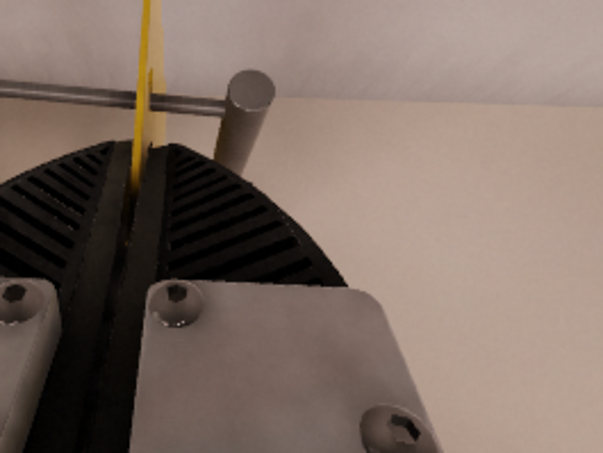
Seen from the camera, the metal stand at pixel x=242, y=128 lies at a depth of 12.5 cm.
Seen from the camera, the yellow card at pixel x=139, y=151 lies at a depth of 9.9 cm.
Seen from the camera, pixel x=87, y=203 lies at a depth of 8.6 cm.
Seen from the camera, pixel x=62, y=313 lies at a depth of 6.5 cm.
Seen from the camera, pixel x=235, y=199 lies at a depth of 9.8 cm.
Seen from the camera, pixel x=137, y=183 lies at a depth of 9.8 cm.
